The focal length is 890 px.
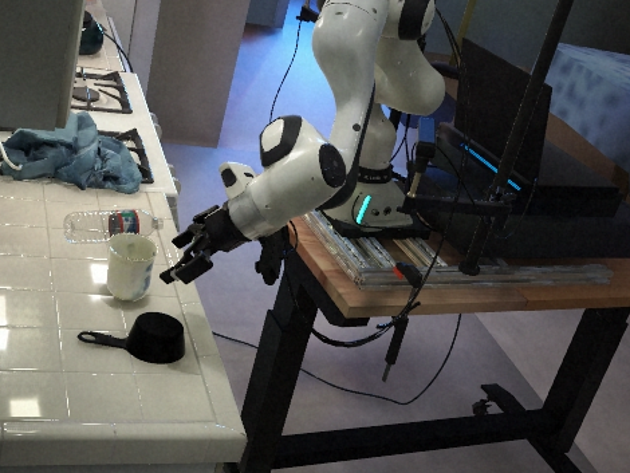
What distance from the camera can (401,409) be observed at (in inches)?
120.20

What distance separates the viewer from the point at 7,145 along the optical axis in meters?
1.84

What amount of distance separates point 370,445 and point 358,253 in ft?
2.56

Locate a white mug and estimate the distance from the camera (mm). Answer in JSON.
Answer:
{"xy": [142, 253], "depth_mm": 1585}

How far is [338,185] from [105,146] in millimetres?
855

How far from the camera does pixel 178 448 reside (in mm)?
1307

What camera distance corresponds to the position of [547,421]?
9.242 feet

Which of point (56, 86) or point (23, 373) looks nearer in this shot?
point (56, 86)

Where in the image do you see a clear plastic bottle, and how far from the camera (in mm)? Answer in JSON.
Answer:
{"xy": [95, 229], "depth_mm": 1666}

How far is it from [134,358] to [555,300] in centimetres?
106.3

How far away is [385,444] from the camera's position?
252.8 cm

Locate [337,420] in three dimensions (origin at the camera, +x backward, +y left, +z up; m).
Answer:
(-2.912, -0.071, -0.596)

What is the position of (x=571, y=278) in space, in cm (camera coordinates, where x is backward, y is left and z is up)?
(-213.9, -61.0, -9.8)

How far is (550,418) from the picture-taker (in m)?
2.83

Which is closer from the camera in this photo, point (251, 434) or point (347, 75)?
point (347, 75)

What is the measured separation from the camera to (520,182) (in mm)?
1978

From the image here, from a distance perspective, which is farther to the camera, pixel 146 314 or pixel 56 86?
pixel 146 314

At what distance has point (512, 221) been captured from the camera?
6.636ft

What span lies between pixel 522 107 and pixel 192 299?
2.552ft
